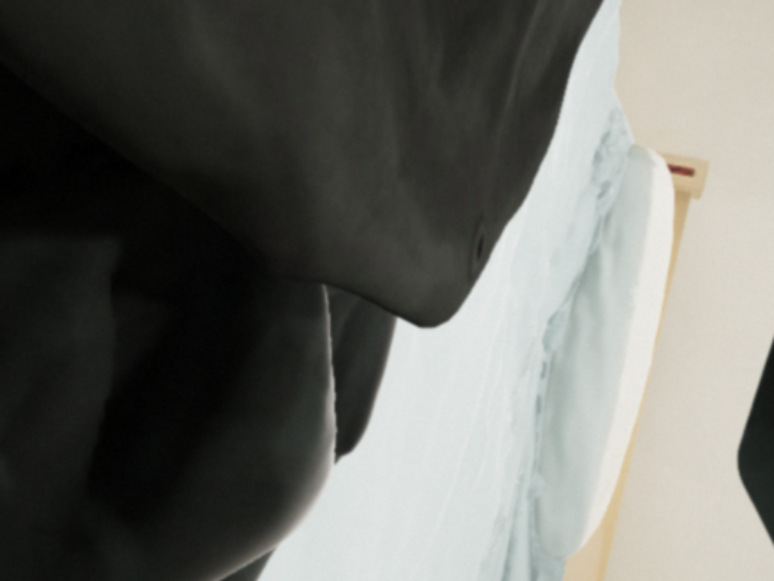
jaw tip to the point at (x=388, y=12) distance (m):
0.029
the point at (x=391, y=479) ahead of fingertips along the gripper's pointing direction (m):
0.283
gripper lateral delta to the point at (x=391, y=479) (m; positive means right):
+0.028
